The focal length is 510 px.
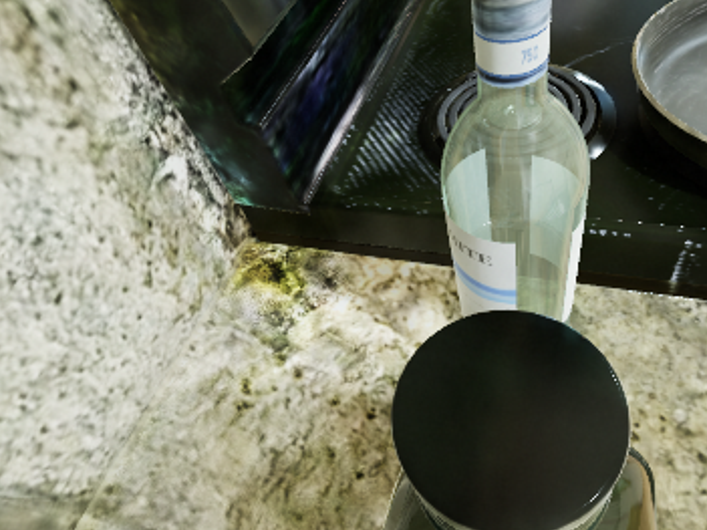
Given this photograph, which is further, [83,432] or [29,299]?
[83,432]

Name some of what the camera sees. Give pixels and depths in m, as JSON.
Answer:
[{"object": "clear glass bottle", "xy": [526, 140], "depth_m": 0.216}]

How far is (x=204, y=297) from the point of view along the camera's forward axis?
1.661 ft

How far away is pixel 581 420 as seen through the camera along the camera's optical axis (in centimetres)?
6.1

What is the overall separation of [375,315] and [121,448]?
23.0cm

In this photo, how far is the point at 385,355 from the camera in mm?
426

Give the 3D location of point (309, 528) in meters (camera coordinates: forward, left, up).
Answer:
(0.357, 0.027, -0.185)

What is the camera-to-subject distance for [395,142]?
0.51 meters

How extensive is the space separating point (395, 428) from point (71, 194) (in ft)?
1.21

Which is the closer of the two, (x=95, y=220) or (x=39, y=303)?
(x=39, y=303)

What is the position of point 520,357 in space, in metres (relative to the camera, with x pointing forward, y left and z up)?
(0.068, -0.024, -0.013)

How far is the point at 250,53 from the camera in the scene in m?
0.36

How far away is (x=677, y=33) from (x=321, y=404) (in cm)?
48.0

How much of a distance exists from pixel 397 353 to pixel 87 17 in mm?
320

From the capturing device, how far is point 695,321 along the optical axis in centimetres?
36.8

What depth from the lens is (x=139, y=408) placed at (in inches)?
17.74

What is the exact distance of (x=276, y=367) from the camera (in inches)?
17.62

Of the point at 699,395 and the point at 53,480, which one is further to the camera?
the point at 53,480
